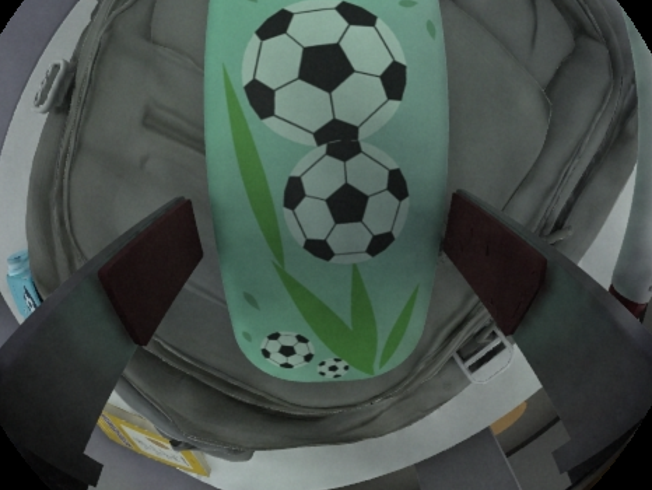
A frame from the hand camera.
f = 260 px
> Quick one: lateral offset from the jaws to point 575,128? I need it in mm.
Estimate: 144 millimeters to the right.
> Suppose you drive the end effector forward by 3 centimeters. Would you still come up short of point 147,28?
yep
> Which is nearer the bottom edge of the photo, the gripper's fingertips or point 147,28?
The gripper's fingertips are closer to the bottom edge than point 147,28.
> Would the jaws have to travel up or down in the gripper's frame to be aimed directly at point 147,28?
The gripper should go up.
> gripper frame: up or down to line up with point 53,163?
Shift up.
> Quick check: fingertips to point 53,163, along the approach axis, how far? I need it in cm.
That'd be 3.4 centimeters.
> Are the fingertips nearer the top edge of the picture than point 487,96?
Nope.
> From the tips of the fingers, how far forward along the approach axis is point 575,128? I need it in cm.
I'd say 2.8 centimeters.
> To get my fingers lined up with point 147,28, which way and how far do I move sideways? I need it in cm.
Estimate: 8.7 centimeters to the left.
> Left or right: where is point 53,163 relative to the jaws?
Left, that's it.
